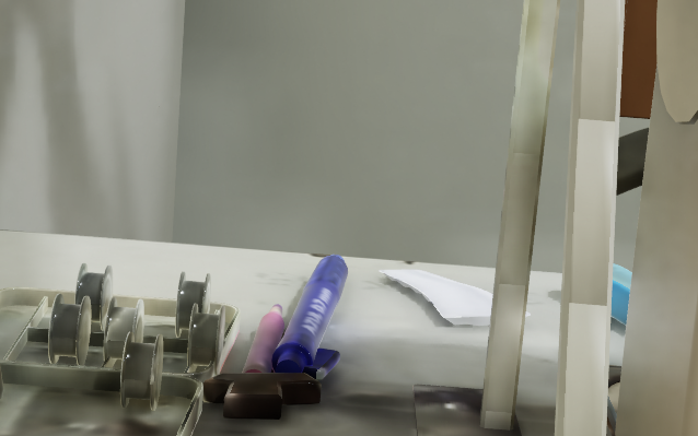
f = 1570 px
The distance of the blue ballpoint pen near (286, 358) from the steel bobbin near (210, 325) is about 0.023 m.
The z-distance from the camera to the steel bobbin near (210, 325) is 0.444 m.
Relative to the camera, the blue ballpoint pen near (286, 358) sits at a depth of 0.443 m.
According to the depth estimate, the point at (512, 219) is 0.415 m from the camera.
